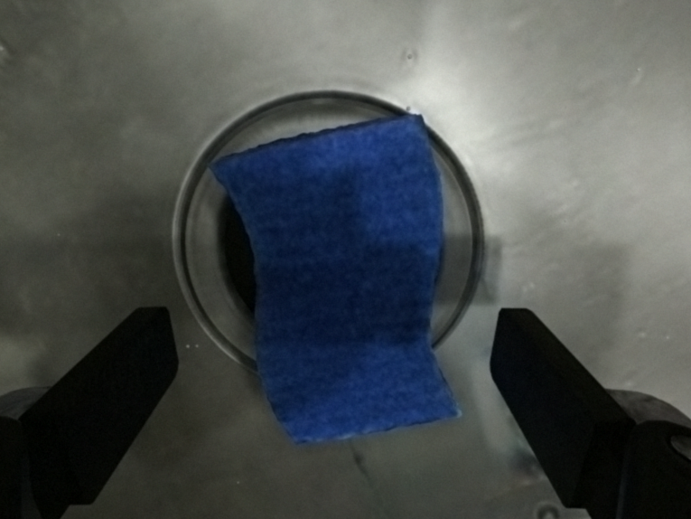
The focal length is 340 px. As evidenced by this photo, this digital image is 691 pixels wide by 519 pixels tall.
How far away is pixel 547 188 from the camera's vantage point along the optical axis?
125 millimetres

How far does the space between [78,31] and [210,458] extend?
6.75 inches

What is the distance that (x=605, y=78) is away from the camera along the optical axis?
0.113 metres

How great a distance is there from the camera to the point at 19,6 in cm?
10.2

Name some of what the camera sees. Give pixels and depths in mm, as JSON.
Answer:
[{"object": "blue sponge cloth", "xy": [311, 248], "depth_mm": 113}]

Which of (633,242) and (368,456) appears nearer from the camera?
(633,242)

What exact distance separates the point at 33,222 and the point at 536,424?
0.171 meters

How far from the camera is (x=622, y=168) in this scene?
0.400 ft

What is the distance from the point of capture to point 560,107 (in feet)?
0.381

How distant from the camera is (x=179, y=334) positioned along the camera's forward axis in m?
0.143

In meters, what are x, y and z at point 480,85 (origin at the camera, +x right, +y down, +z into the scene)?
(0.047, -0.060, 0.115)

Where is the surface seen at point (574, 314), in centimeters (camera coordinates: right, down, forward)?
(9.2, 2.1, 13.9)

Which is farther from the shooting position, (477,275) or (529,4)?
(477,275)

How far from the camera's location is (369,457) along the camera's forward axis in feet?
0.518

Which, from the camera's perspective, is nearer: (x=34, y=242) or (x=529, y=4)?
(x=529, y=4)

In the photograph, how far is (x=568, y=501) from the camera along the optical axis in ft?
0.209

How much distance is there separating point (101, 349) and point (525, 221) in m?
0.136

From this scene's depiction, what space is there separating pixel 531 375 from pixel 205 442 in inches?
5.56
